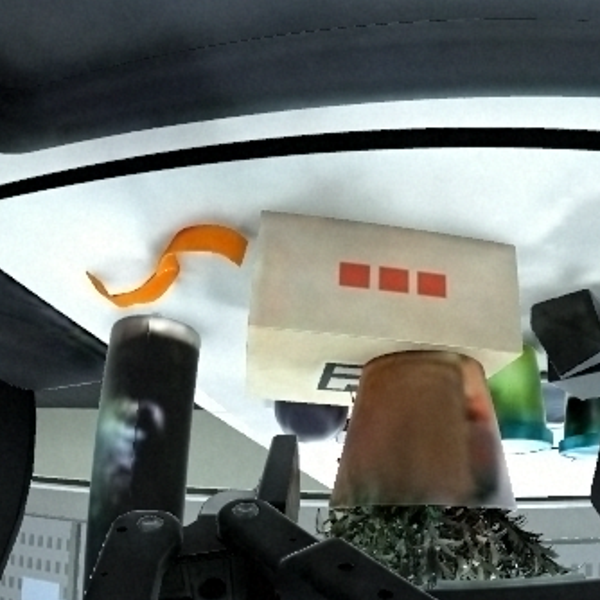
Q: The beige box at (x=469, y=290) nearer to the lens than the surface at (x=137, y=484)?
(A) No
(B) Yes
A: (B)
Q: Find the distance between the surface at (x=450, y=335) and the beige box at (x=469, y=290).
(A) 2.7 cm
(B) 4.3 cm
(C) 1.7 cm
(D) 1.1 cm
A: (A)
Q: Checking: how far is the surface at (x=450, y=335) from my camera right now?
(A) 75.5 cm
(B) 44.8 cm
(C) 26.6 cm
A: (C)
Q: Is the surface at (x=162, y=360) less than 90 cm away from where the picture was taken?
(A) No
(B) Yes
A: (B)
